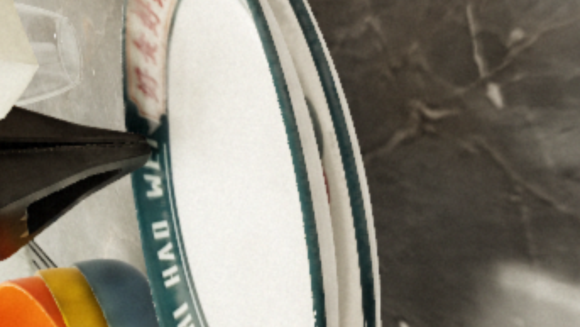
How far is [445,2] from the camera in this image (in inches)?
4.66

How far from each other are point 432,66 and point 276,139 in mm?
46

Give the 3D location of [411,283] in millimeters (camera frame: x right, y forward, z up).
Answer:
(37, 144, -37)

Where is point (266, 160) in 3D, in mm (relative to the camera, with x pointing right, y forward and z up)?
(-7, 147, 1)

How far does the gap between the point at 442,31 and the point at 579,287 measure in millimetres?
67

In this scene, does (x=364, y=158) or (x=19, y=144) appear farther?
(x=19, y=144)

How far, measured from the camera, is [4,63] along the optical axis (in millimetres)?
130

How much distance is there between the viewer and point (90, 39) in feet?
1.10

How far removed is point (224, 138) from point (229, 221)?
1.28 inches

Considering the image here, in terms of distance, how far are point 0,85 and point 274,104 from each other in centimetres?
7.2

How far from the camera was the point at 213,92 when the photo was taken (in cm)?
18.3

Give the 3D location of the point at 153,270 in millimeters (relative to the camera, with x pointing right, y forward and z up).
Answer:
(-71, 254, -56)

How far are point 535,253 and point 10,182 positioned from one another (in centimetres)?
17.5

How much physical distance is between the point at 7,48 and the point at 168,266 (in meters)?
0.14

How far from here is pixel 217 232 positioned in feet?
0.66

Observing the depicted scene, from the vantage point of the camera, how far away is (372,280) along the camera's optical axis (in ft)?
0.29

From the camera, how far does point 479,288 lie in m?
0.12

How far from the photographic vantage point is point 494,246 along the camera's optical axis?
119 mm

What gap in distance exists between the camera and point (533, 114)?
10.5 cm
